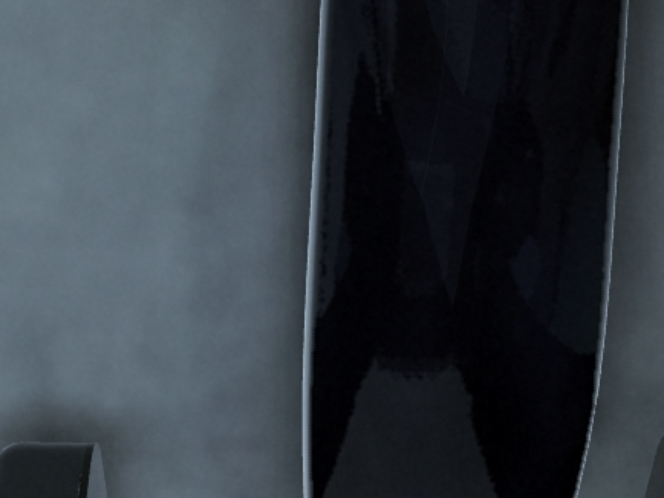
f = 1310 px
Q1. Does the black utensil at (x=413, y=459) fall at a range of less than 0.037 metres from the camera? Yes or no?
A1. No

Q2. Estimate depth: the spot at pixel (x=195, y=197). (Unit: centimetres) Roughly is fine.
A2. Roughly 8 centimetres.

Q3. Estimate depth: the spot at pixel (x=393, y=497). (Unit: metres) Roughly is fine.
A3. Somewhere near 0.08 metres.

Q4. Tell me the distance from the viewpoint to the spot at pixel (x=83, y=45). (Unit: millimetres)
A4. Approximately 70 millimetres.

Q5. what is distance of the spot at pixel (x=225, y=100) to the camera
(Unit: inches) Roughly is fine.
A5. Looks like 3 inches.

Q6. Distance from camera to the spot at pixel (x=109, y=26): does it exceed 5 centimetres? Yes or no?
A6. Yes

